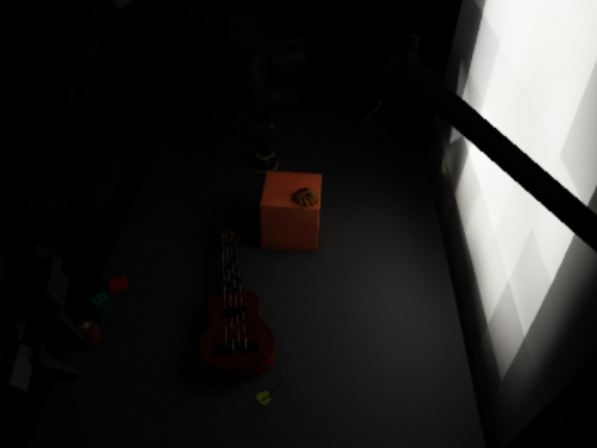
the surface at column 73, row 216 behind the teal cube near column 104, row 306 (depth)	277 millimeters
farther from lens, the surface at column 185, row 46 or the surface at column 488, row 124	The surface at column 185, row 46
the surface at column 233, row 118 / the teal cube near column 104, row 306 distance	630 millimeters
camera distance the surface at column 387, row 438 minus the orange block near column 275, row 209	-206 millimeters
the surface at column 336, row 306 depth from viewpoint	910 millimeters
